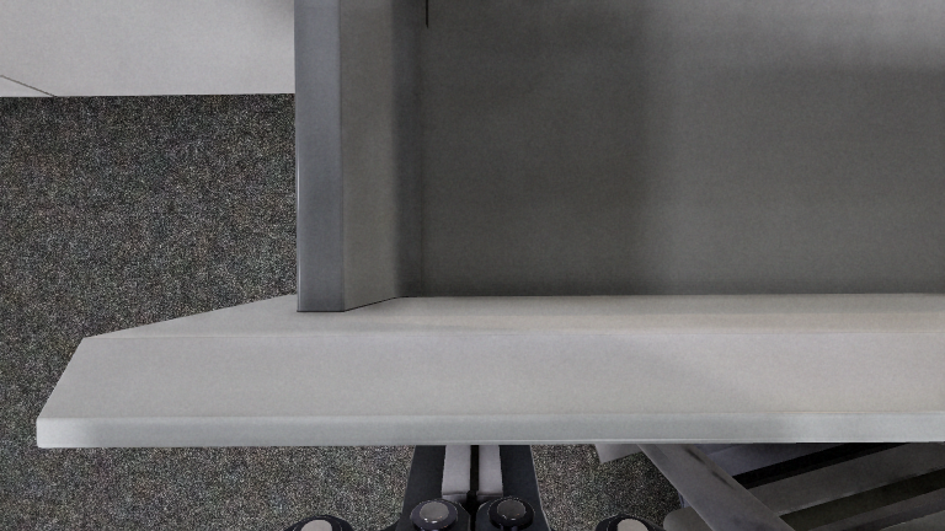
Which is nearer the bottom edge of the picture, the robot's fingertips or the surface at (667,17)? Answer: the robot's fingertips
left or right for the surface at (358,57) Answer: left
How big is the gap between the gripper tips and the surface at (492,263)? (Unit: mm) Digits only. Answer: 103
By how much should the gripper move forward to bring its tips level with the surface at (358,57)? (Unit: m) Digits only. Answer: 0.072
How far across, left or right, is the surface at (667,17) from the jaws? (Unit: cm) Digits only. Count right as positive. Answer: +7.4
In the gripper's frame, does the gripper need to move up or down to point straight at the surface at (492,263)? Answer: up
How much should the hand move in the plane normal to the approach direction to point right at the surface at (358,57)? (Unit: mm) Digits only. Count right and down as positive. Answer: [-35, -89]
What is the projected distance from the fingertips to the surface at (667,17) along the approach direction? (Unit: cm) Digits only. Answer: 12.5
